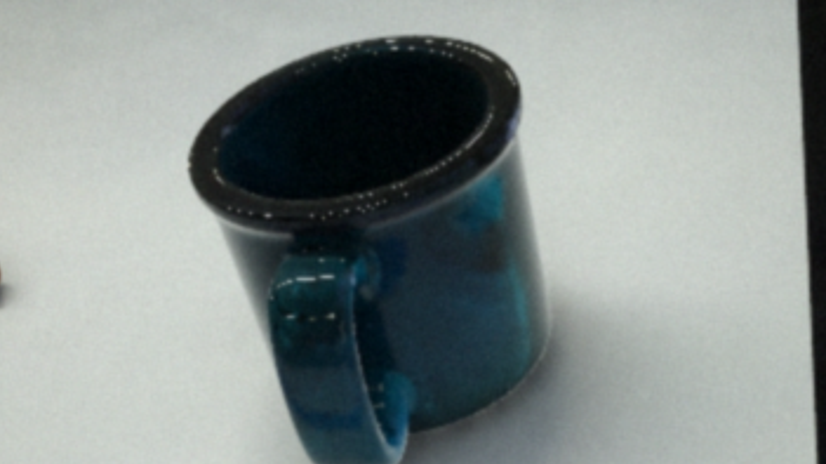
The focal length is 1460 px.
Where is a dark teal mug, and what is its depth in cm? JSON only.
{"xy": [410, 260], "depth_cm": 42.2}
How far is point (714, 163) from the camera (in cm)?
54.3
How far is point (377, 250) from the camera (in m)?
0.419
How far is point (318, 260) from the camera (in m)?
0.410
